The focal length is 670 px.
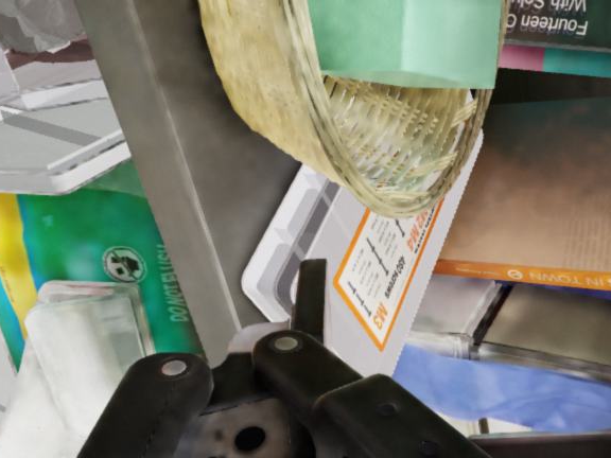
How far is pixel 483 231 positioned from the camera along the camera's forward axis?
34.3cm

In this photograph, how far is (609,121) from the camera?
355 millimetres

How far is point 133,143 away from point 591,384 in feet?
0.70

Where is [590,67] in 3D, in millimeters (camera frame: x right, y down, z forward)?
(135, -77, 310)

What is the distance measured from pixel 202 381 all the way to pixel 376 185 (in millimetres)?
137

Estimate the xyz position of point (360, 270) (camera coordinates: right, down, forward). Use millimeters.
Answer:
(23, 17, 273)

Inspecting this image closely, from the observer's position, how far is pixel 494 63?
23.2cm

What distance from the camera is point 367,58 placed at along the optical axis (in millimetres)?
181

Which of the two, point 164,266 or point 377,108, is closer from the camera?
point 377,108

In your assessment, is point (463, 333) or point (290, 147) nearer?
point (290, 147)

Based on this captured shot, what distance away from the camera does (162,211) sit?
24.1 centimetres

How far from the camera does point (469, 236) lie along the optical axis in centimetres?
34.5

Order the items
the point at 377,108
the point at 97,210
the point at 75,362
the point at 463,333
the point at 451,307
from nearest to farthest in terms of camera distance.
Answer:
1. the point at 377,108
2. the point at 463,333
3. the point at 451,307
4. the point at 97,210
5. the point at 75,362

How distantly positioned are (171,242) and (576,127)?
0.24m

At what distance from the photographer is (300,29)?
0.16m

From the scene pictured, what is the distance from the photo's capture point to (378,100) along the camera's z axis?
0.891 feet

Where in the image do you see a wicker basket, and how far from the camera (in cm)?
(294, 113), 18.4 cm

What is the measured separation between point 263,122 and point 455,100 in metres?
0.10
